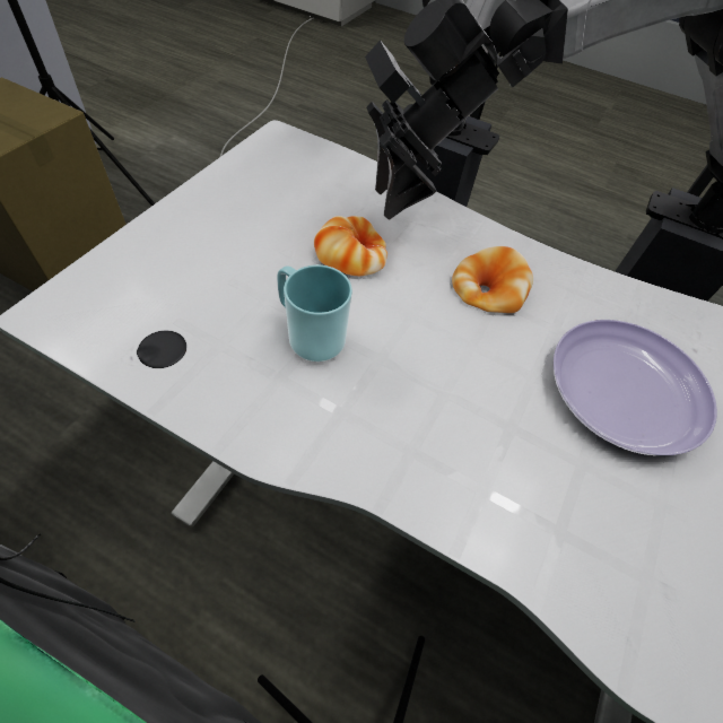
> Looking at this photo, is the orange striped bread at x=340, y=243 or the surface at x=80, y=421 farther from where the picture was taken? Reply in plain English.
Probably the surface at x=80, y=421.
> Depth ordering question: the purple plate at x=599, y=384 in front of the surface at x=463, y=703 relative to the camera? Return a boolean.
True
> depth from camera for the teal mug at x=302, y=294
No need to be exact. Reply in plain English.
Roughly 60 centimeters.
> Of the surface at x=81, y=548 and the surface at x=385, y=89, which sits deeper in the scene? Reply in plain English.
The surface at x=81, y=548, by depth.
> Does the camera see the surface at x=470, y=542 at a greater distance than the surface at x=637, y=207? Return a boolean.
False
